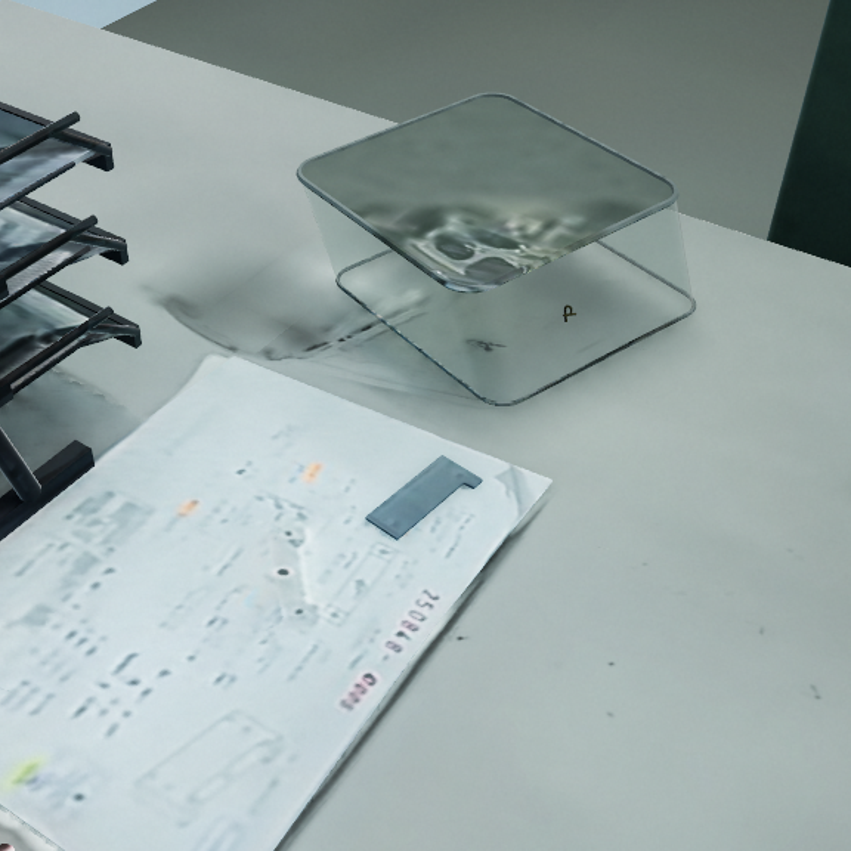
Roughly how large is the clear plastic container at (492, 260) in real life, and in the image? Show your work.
Real size ≈ 20.3 cm
Opposite edges: (356, 302), (673, 181)
Size in pixels = √((673 − 356)² + (302 − 181)²) = 339 px
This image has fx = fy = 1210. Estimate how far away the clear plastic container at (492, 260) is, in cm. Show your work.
Depth = focal length × real size ÷ size in pixels = 1210 × 20.3 ÷ 339 = 72.5 cm
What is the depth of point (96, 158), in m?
0.617
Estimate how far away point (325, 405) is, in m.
0.710
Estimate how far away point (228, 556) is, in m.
0.626
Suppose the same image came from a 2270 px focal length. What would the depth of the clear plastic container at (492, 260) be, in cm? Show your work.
Depth = focal length × real size ÷ size in pixels = 2270 × 20.3 ÷ 339 = 135.9 cm
